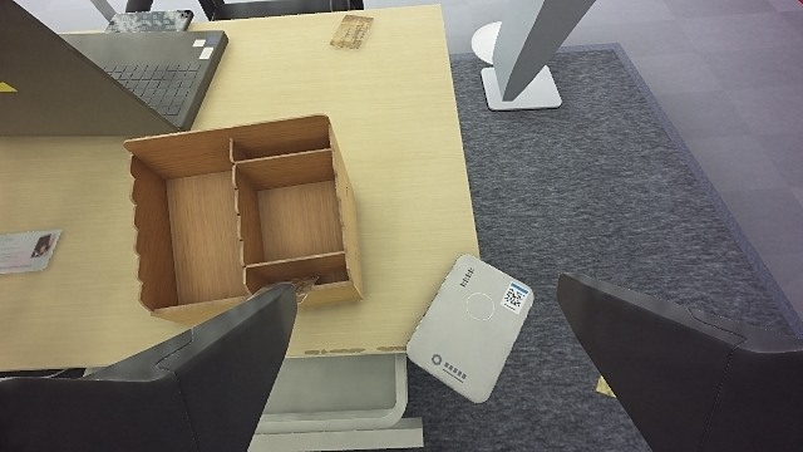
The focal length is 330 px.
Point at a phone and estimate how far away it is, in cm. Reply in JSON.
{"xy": [119, 25], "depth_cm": 59.0}
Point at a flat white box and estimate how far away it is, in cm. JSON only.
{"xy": [488, 332], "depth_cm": 31.4}
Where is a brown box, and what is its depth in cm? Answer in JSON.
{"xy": [190, 241], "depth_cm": 33.9}
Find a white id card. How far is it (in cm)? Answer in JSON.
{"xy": [11, 247], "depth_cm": 40.3}
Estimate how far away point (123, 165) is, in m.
0.46
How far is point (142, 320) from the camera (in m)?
0.36
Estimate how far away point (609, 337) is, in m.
0.09
